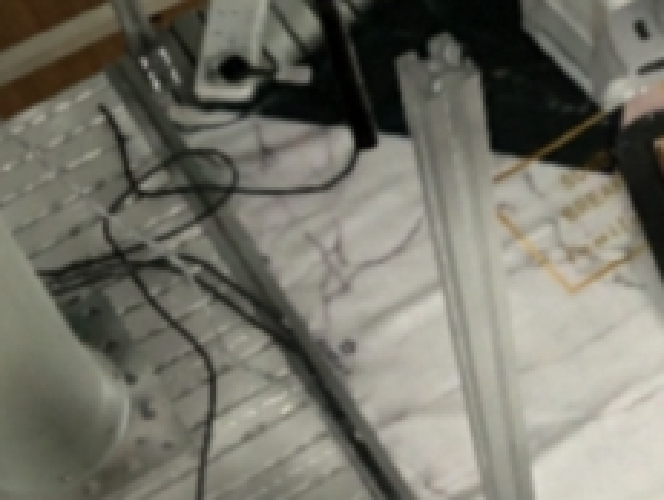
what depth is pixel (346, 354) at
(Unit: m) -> 1.70
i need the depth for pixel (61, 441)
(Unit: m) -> 1.53
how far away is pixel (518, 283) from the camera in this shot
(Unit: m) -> 1.72
